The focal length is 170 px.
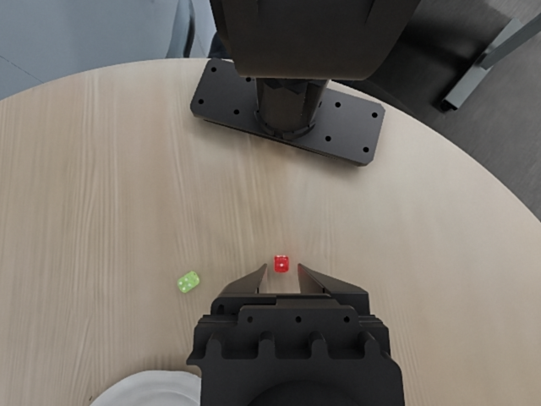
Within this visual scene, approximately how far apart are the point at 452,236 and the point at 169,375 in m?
0.307

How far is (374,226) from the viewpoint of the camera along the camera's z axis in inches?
7.22

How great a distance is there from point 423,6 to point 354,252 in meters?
1.797

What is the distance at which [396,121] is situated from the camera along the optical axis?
0.199 meters

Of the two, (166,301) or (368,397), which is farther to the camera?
(166,301)

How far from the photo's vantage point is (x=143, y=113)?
19.9 cm

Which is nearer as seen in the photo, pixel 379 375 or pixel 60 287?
pixel 379 375

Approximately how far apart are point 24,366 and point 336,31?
357 mm

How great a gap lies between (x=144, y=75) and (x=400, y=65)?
1407 mm

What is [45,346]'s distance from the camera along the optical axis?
0.168 m

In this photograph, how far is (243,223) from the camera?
0.184 m

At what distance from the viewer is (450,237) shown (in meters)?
0.182

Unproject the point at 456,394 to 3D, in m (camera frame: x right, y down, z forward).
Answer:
(0.177, 0.182, 0.164)

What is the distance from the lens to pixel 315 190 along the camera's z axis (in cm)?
18.8

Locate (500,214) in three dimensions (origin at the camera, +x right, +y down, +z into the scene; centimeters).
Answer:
(24.7, 1.2, 18.5)

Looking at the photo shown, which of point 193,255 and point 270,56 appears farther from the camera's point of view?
point 193,255

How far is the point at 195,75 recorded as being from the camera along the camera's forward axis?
0.206 meters

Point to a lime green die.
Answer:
(185, 285)
